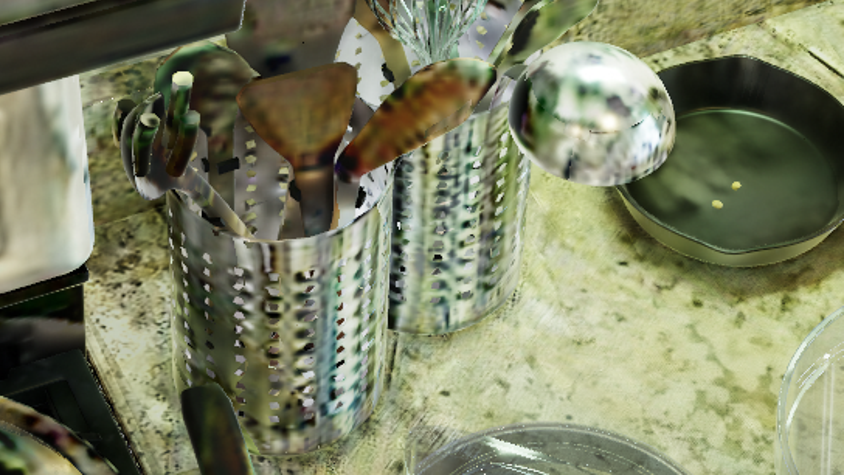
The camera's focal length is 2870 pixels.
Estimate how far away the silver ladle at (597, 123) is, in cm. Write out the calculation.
True size: about 8.2 cm
Opposite edges: (543, 53), (639, 178)
Apparent size = sqrt((639 - 543)^2 + (178 - 53)^2) = 158 px
Distance = focal length * true size / apparent size = 2870 * 8.2 / 158 = 148.9 cm
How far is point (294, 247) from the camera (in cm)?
145.7
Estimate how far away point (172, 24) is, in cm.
109.2
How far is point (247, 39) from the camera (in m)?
1.490
